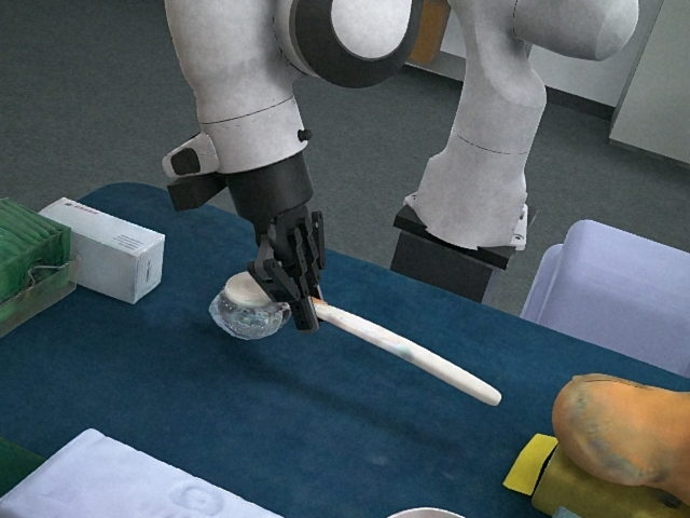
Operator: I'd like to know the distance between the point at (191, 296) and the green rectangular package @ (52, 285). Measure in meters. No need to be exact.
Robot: 0.15 m
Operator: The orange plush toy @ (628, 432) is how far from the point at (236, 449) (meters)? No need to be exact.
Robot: 0.34 m
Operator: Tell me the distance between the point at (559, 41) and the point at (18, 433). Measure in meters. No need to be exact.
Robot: 0.73 m
